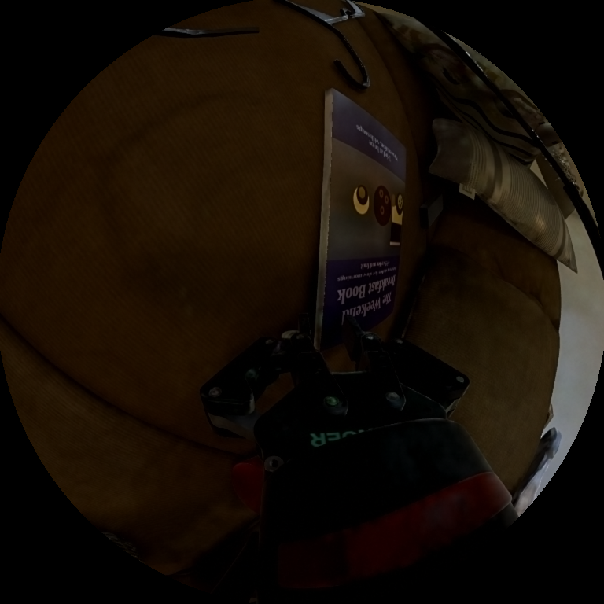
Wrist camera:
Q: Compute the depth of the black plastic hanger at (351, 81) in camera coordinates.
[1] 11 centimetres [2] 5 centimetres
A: 1
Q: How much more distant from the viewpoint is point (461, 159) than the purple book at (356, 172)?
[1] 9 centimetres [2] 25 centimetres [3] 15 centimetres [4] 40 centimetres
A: 1
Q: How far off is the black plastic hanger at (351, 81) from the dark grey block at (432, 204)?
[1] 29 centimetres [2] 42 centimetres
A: 1
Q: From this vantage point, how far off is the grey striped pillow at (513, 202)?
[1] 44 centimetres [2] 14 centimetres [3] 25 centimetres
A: 3
